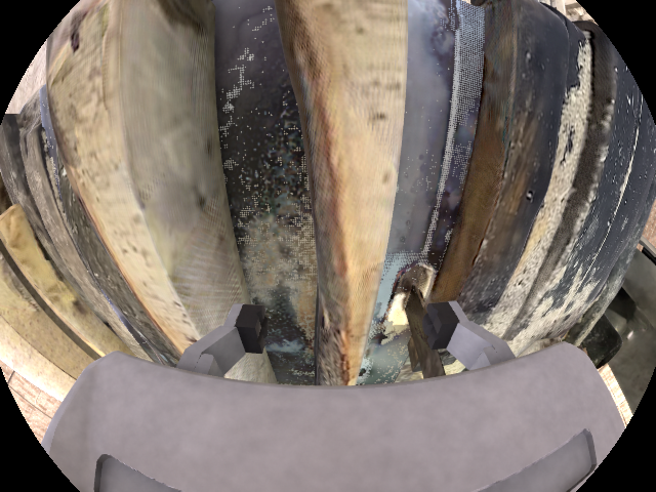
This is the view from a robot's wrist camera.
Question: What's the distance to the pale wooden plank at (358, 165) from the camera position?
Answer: 103 millimetres

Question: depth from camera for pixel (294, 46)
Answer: 85 millimetres

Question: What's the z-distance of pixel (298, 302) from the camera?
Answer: 305 millimetres

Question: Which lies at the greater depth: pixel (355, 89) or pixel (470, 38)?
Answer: pixel (470, 38)

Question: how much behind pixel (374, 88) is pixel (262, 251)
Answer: 177 millimetres

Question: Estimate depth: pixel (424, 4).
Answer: 119 millimetres

